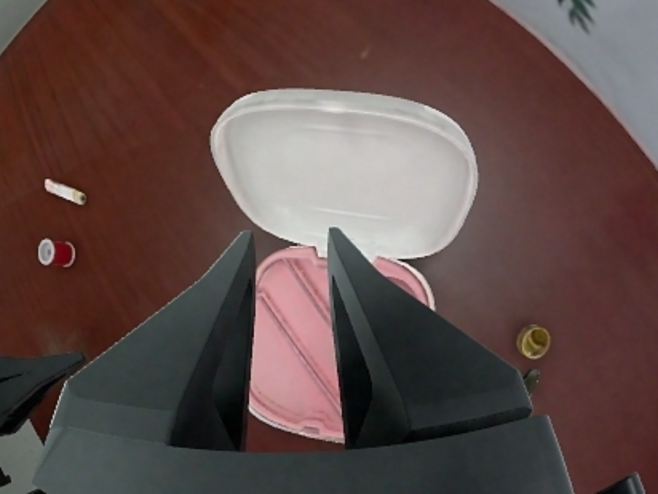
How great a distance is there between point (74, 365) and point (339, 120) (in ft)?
0.617

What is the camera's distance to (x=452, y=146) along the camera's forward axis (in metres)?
0.143

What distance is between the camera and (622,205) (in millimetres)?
231

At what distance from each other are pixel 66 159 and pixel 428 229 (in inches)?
13.08

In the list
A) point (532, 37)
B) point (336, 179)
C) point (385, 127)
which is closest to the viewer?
point (385, 127)

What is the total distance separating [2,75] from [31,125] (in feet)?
0.458

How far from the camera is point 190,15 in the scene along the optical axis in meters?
0.295

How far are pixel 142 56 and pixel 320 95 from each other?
27.6 centimetres

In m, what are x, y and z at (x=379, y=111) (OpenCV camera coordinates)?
(0.017, -0.043, 0.118)

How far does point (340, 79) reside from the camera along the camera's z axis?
26.8cm

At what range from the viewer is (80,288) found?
28.9 centimetres

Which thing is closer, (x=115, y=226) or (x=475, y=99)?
(x=475, y=99)

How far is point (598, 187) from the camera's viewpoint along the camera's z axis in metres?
0.235

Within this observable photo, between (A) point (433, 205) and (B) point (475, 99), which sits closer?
(A) point (433, 205)

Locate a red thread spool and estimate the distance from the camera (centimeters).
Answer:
(48, 251), 27.2 centimeters

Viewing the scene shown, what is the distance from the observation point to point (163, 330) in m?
0.060

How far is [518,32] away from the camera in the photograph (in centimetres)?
25.0

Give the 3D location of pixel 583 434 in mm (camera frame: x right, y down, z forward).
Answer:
(192, 145, 223)
